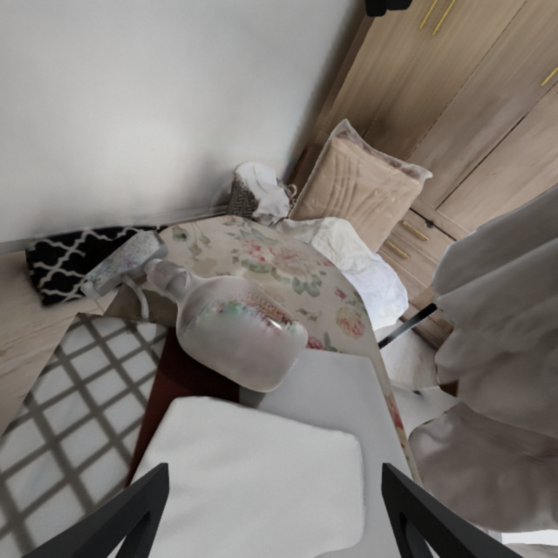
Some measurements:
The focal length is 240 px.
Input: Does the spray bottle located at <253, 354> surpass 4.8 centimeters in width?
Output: yes
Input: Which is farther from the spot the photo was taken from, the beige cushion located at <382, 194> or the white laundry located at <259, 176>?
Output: the white laundry
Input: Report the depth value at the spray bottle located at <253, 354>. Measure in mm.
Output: 202 millimeters
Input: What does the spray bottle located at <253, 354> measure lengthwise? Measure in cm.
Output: 14.4 centimeters
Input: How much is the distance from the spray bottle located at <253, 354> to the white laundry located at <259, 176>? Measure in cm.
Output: 159.1 centimeters
